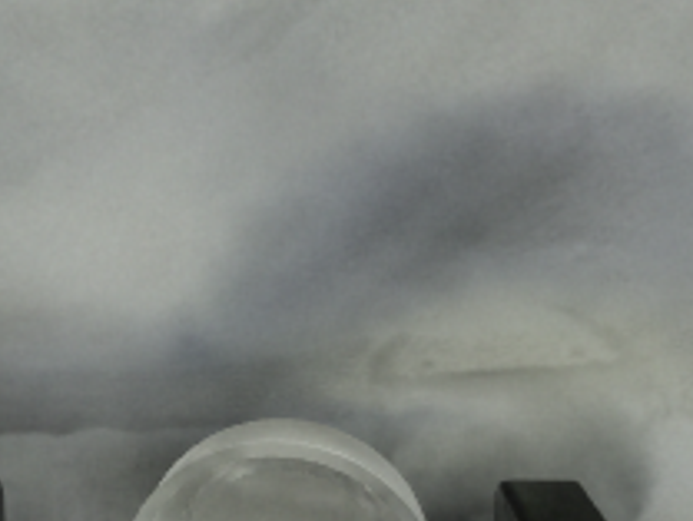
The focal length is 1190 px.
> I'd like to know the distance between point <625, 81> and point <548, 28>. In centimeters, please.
0.7 cm.
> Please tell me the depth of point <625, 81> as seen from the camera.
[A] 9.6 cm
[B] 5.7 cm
[A]
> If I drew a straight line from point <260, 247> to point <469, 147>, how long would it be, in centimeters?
2.0 cm.
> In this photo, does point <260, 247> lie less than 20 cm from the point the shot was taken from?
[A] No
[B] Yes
[B]
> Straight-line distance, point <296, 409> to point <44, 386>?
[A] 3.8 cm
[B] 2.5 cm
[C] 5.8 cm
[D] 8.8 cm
[B]
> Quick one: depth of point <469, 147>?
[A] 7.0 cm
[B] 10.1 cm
[B]
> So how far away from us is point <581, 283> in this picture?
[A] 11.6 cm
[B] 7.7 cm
[A]
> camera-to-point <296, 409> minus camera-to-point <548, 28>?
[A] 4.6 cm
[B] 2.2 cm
[B]
